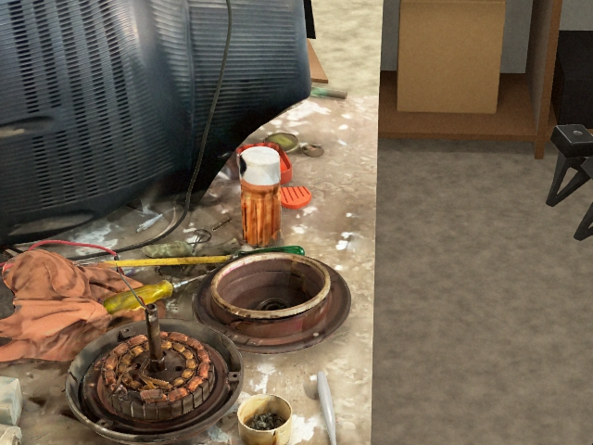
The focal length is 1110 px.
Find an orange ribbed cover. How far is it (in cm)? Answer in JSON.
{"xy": [290, 201], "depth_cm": 160.6}
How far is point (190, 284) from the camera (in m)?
1.46
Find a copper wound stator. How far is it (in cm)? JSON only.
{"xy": [143, 375], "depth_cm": 120.5}
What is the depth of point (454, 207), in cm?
300.7
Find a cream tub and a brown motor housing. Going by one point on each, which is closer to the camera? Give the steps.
Cream tub: pixel (244, 417), depth ≈ 123.5 cm
Brown motor housing: pixel (233, 304), depth ≈ 141.2 cm
Comparison: 123.5 < 141.2
Closer: cream tub
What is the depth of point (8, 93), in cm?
137.5
